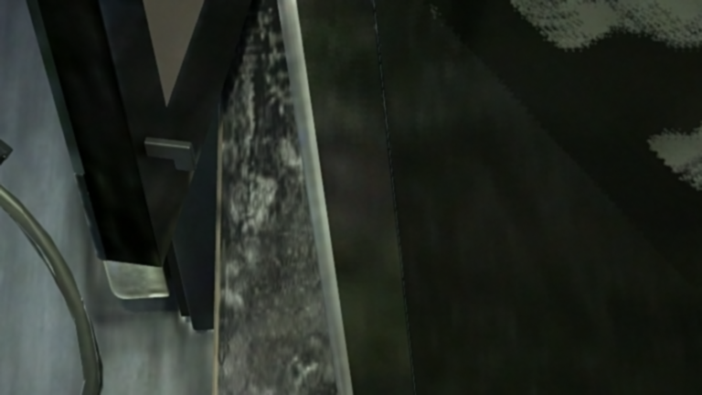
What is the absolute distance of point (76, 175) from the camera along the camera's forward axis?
3.295ft

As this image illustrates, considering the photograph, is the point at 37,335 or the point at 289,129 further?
the point at 37,335

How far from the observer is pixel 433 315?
890 mm

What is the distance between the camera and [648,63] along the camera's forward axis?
0.776 meters

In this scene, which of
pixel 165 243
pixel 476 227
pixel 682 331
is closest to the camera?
pixel 476 227

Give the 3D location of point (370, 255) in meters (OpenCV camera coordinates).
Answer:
(0.008, 0.022, 0.858)

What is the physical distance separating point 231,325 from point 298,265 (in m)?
0.045

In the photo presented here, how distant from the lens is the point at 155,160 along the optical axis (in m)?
1.015

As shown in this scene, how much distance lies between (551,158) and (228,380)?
10.59 inches

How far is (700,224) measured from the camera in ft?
2.779

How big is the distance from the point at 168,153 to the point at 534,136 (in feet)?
0.789

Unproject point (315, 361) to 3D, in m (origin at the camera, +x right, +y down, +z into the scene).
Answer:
(-0.016, 0.075, 1.033)

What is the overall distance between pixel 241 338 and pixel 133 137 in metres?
0.121

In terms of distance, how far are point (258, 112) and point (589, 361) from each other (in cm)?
27.9

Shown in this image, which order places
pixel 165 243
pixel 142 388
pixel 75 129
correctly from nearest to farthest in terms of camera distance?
pixel 75 129, pixel 165 243, pixel 142 388

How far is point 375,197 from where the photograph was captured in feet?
2.726

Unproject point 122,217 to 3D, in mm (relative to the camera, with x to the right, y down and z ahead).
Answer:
(-104, 9, 1022)

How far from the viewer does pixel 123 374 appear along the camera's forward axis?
6.821 feet

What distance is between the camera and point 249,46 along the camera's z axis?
1159 mm

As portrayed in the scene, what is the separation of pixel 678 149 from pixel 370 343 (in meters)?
0.162

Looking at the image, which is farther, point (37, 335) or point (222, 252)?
point (37, 335)

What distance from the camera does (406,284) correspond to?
2.865 feet

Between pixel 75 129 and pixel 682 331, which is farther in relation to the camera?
pixel 75 129
